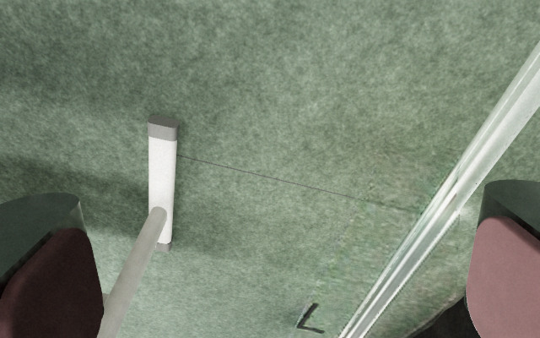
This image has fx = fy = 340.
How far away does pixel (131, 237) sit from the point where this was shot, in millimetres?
1009

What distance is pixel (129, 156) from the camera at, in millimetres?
829

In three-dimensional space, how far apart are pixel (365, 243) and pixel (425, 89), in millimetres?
458

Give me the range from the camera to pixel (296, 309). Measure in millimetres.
1172

